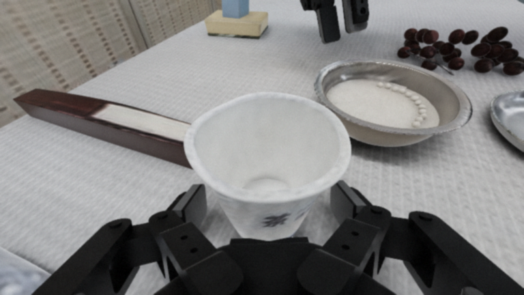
Prompt: Which is nearer the gripper: the dark red grapes at (456,37), or the steel bowl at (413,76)?
Response: steel bowl

Prompt: For alignment with the beige rectangular block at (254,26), how should the TCP move across and up or down in its own frame in cm? Number only. Positive means right and up.
Response: [-2.3, 19.1]

Prompt: how far ahead of the gripper tips is the beige rectangular block along its axis
Give it in cm. Number only.
Response: 30.2

Prompt: Is the TCP nearer the long dark red box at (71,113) or the white paper cup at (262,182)?
Response: white paper cup

Prompt: Is pixel (20,163) left or right of the gripper, and by how much in cm? Number only. Count right as positive.
Response: -23.7

Prompt: Looking at the gripper, is pixel (419,100) off to its left or its right?
Response: right

Prompt: What is the lateral distance, with direction, from the gripper tips to pixel (423,113) in cm? Number only. Positive means right.
Response: 14.9

